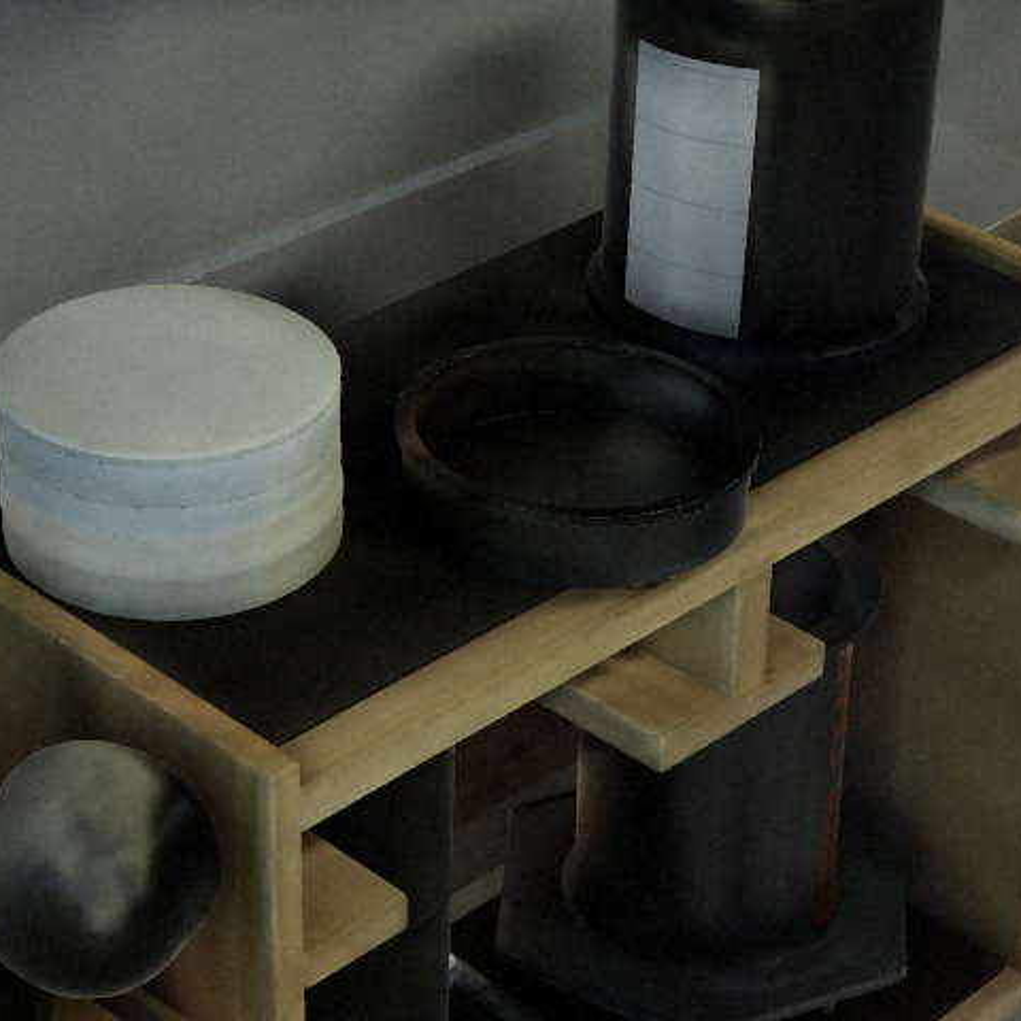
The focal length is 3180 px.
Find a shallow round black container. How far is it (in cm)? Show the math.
Location: (543, 456)
Edge pixels: (402, 462), (757, 462)
Apparent size = 757 - 402 = 355 px
Actual size ≈ 6.8 cm
Distance from the camera = focal length * actual size / apparent size = 3180 * 6.8 / 355 = 60.9 cm
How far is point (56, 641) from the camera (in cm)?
57.6
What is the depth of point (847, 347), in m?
0.669
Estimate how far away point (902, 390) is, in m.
0.666
